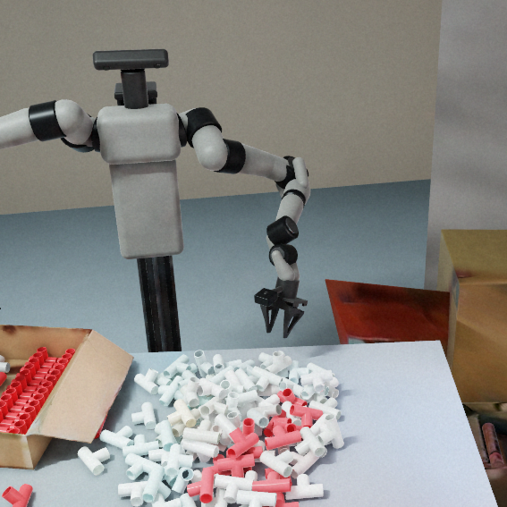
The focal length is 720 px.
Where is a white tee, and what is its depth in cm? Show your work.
Location: (144, 449)
Endpoints: (122, 448), (158, 442)
Size in pixels = sqrt((158 - 122)^2 + (448 - 442)^2) = 36 px
Real size: about 7.3 cm
Distance from the camera = focal length * real size / size in pixels = 720 * 7.3 / 36 = 146.0 cm
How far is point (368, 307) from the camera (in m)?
2.368
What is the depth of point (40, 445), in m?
1.502
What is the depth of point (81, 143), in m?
1.818
